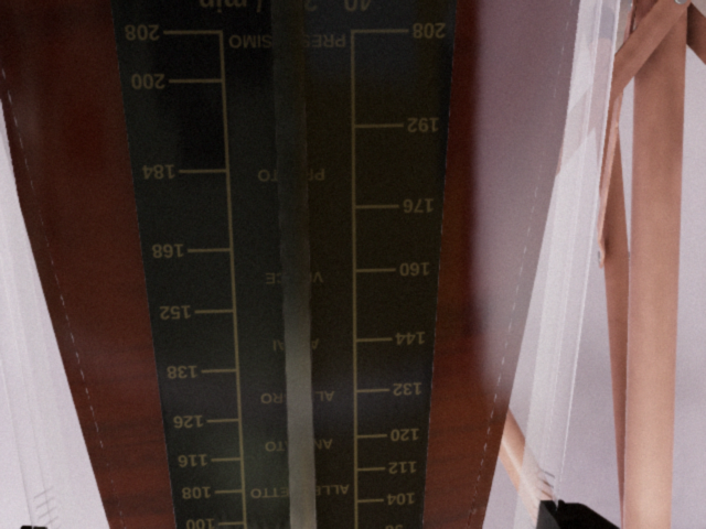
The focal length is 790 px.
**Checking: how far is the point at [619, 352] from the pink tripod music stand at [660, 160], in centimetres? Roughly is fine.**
12 cm.

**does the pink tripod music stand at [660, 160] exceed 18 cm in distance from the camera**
Yes.

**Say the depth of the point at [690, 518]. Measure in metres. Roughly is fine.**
0.70 m.

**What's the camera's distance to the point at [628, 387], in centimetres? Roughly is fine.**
32 cm.

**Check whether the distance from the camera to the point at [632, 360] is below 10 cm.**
No.

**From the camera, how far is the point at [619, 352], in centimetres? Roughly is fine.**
39 cm.

